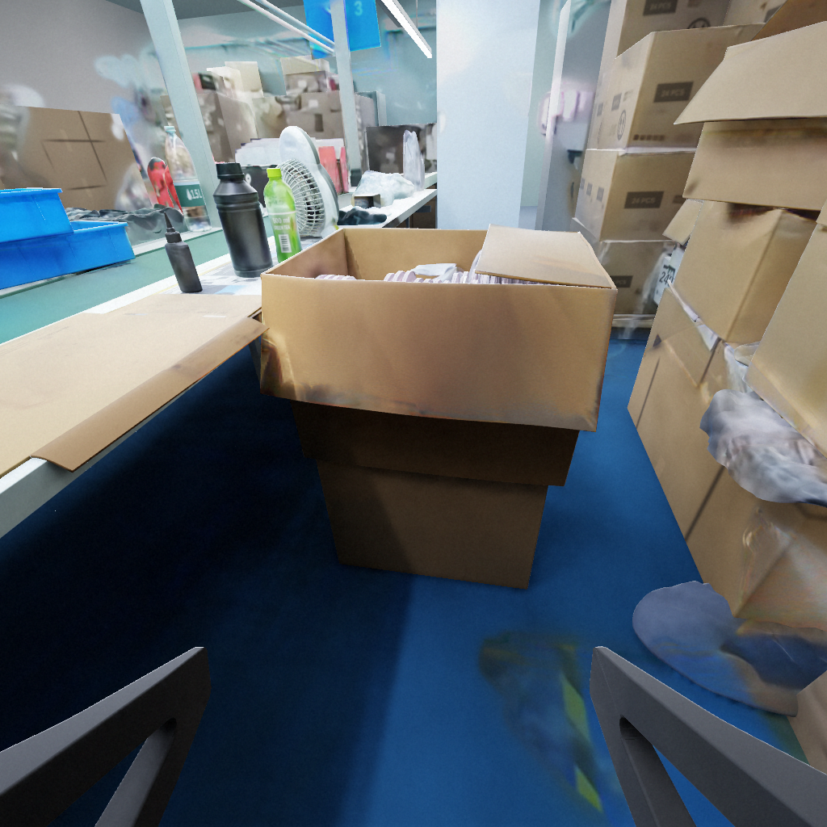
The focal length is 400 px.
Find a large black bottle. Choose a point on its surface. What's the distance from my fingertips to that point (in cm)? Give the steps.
Where the fingertips would meet: pixel (400, 667), depth ≈ 10.3 cm
Large black bottle: pixel (245, 203), depth ≈ 81.9 cm
Forward = object depth - fingertip depth = 81.9 - 10.3 = 71.6 cm
Right of the fingertips ≈ -34.3 cm
Down from the fingertips ≈ -49.9 cm
Total distance = √(forward² + right² + down²) = √(71.6² + (-34.3)² + (-49.9)²) = 93.8 cm
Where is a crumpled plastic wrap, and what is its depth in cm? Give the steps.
Location: (728, 425)
Opposite edges: (710, 404), (820, 506)
Apparent size = √((820 - 710)² + (506 - 404)²) = 150 px
Real size ≈ 28.5 cm
Depth = focal length × real size / apparent size = 400 × 28.5 / 150 = 76.0 cm
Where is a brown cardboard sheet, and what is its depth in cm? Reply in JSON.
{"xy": [61, 409], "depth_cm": 43.6}
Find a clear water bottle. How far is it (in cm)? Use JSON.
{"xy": [180, 167], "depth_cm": 137.4}
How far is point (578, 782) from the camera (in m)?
0.752
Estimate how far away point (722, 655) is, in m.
0.863
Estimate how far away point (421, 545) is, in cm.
105.8
